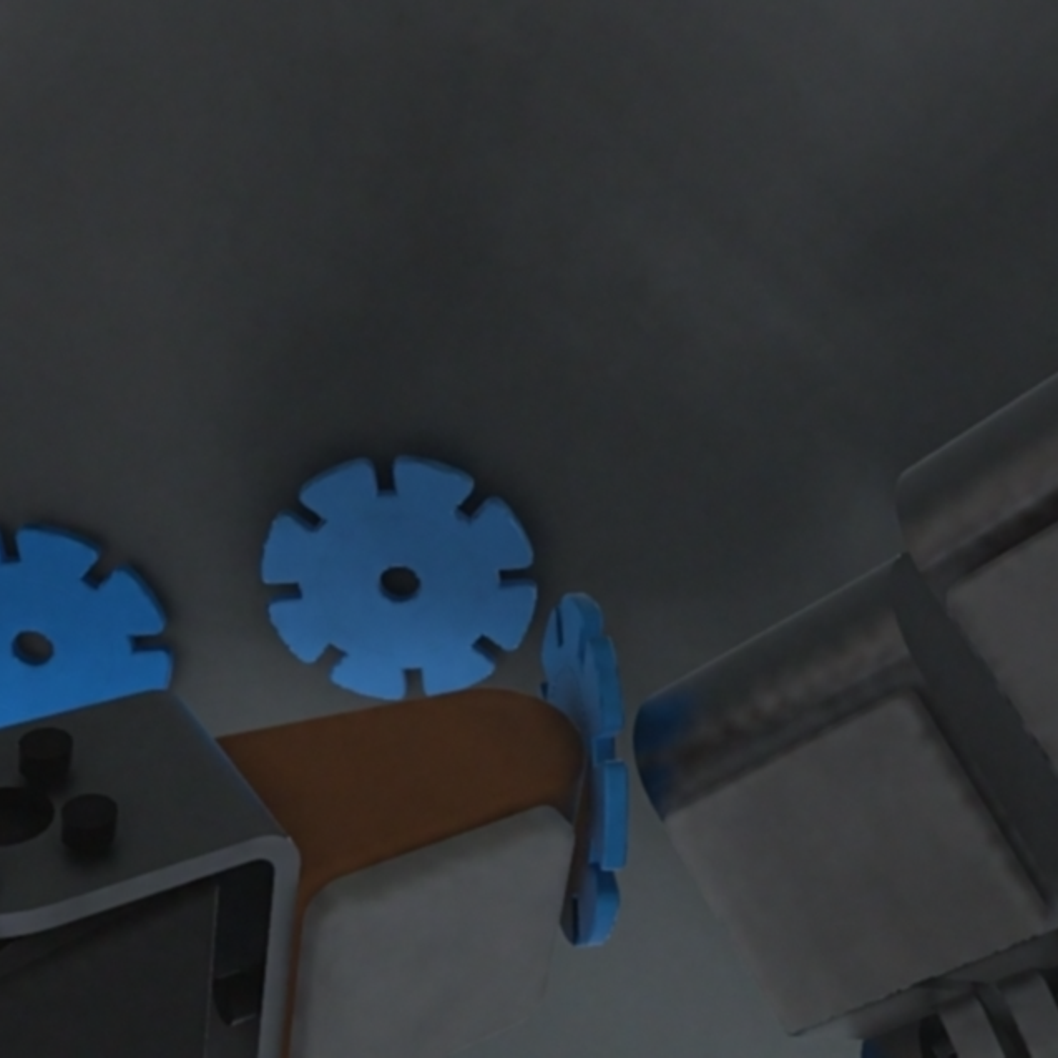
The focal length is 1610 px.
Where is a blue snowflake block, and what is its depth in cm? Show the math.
Location: (394, 525)
Endpoints: (298, 587), (531, 562)
Size in the image = sqrt((531 - 298)**2 + (587 - 562)**2) = 234 px
True size ~ 2.7 cm
Distance from the camera = focal length * true size / size in the image = 1610 * 2.7 / 234 = 18.6 cm
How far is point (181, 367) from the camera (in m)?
0.180
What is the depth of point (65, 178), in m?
0.171
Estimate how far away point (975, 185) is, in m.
0.174
